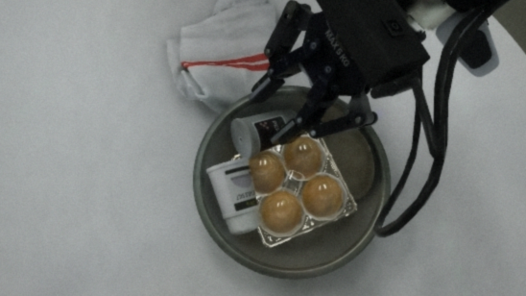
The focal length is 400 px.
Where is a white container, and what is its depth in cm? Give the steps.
Location: (235, 190)
Edges: (226, 161), (246, 232)
Span in pixels = √((246 - 226)² + (232 - 161)²) = 74 px
Physical span ≈ 7.1 cm
Depth = focal length × physical span / span in pixels = 400 × 7.1 / 74 = 38.4 cm
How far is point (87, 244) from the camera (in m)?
0.440
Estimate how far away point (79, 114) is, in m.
0.486
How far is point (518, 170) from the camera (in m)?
0.513
